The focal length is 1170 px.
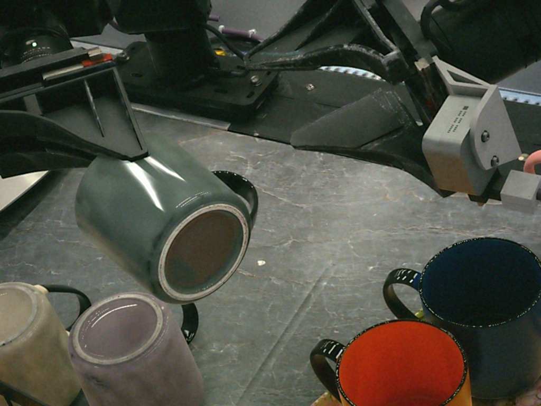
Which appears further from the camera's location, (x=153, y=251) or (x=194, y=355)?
(x=194, y=355)

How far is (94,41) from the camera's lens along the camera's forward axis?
1358 millimetres

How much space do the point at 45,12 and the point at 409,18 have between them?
1.050ft

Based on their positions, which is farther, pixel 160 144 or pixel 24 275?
pixel 24 275

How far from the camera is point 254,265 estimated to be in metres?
1.026

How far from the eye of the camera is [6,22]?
2.781 feet

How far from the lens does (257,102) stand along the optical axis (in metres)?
1.169

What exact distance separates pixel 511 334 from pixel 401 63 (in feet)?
0.814

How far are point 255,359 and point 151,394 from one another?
0.108 meters

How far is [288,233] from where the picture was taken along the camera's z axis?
1048mm

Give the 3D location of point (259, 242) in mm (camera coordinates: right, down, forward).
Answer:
(-10, 35, 1047)

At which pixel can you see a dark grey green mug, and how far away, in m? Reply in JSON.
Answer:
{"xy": [143, 222], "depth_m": 0.732}

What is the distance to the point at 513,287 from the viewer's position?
883 mm

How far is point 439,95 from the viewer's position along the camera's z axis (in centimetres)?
67.7

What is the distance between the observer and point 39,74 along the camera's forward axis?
32.16 inches

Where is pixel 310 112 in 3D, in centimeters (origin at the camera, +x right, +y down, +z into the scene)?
(4.0, -9.0, 117.0)

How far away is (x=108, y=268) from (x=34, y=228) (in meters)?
0.111

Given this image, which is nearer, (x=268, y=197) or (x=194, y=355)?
(x=194, y=355)
